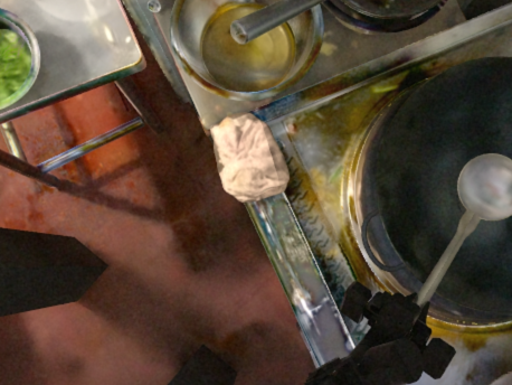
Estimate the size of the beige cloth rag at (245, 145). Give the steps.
True size: about 17.1 cm
Edges: (236, 113), (261, 199)
Size in pixels = sqrt((261 - 236)^2 + (199 - 113)^2) = 90 px
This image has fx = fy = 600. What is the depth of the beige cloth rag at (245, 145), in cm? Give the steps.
Depth = focal length * true size / size in pixels = 600 * 17.1 / 90 = 114.0 cm
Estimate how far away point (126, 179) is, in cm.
189.8
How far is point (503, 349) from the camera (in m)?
1.184
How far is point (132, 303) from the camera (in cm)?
185.1
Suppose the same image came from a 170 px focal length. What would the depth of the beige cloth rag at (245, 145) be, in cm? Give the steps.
Depth = focal length * true size / size in pixels = 170 * 17.1 / 90 = 32.3 cm
